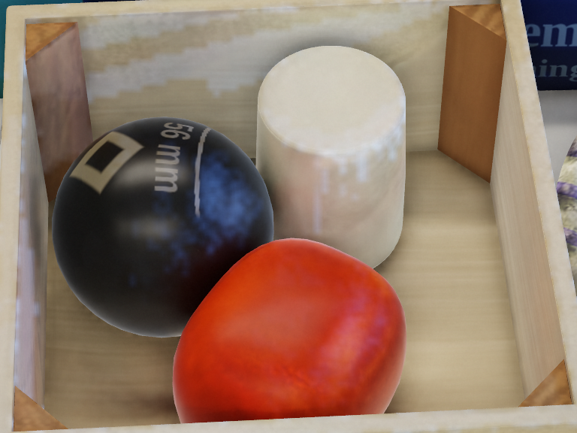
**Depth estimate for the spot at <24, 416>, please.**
16 inches

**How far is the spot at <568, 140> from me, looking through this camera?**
21 inches

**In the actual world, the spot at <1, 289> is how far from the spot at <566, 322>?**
5 inches

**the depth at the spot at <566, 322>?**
17 inches

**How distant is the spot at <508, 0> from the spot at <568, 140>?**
3 inches

